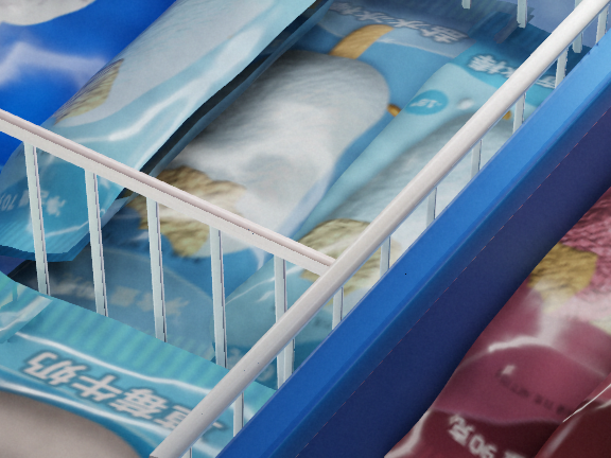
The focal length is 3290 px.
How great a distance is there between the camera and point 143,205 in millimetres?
964

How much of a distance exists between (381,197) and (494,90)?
0.190ft

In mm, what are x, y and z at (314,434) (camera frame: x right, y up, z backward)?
(2, -51, -816)

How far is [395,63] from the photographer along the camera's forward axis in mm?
1007

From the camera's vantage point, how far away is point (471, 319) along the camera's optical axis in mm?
896

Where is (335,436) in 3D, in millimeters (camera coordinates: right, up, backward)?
(8, -53, -847)

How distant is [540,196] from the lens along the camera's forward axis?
0.904m

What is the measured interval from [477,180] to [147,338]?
100mm

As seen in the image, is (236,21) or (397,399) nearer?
(397,399)

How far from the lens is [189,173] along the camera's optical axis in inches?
38.22

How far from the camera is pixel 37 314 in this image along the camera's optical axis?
0.900 meters

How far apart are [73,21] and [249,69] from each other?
2.37 inches

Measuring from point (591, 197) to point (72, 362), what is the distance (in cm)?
16.1

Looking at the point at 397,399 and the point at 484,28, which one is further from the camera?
the point at 484,28

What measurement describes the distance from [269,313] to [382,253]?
8.3 cm

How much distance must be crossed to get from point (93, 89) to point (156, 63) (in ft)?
0.067

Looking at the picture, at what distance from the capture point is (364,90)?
39.28 inches

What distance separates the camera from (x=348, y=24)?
1.021 metres

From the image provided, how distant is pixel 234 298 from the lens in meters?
0.941

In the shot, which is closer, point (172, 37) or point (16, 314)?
point (16, 314)

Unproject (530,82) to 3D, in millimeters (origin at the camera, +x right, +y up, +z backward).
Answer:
(61, 40, -889)
